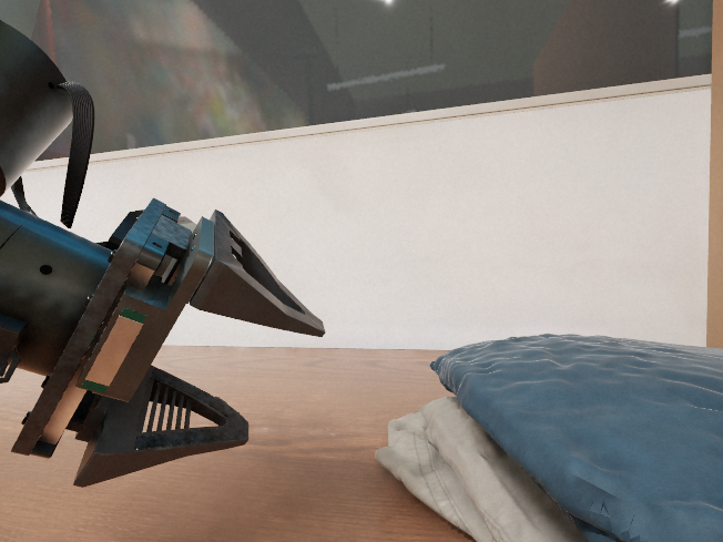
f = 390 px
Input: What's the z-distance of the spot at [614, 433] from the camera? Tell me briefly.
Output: Close to 153 millimeters.
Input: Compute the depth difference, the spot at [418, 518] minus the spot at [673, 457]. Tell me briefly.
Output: It's 115 millimeters deeper.
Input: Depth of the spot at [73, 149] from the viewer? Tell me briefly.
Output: Around 177 millimeters.
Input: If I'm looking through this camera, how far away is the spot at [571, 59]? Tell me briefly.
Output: The depth is 631 millimeters.
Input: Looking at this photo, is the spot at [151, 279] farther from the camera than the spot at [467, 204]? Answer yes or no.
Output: no
